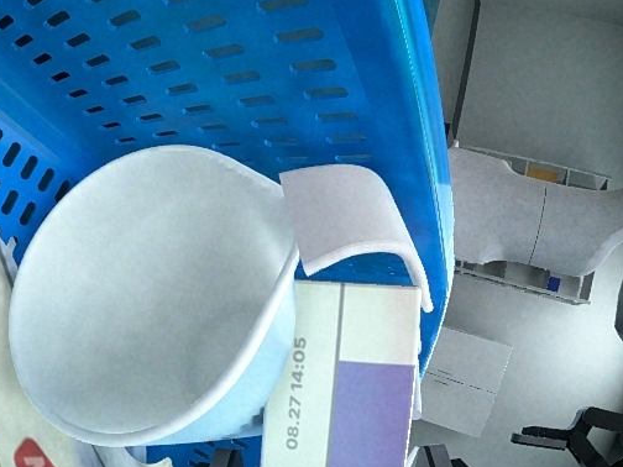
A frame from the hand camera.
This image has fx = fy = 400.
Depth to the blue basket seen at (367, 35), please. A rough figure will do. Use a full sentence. The estimated depth of the blue basket seen at (367, 35) from the camera is 6 centimeters.
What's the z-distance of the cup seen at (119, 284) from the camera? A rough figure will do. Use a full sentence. The cup seen at (119, 284) has a depth from the camera of 13 centimeters.
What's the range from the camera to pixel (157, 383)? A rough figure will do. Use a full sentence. Measured from the camera, pixel (157, 383) is 14 centimeters away.
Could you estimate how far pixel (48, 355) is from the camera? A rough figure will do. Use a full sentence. From where the picture was taken, pixel (48, 355) is about 9 centimeters away.
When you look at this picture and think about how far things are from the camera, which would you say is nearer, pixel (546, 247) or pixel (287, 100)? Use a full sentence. When pixel (546, 247) and pixel (287, 100) are compared by distance to the camera, the closer is pixel (287, 100).
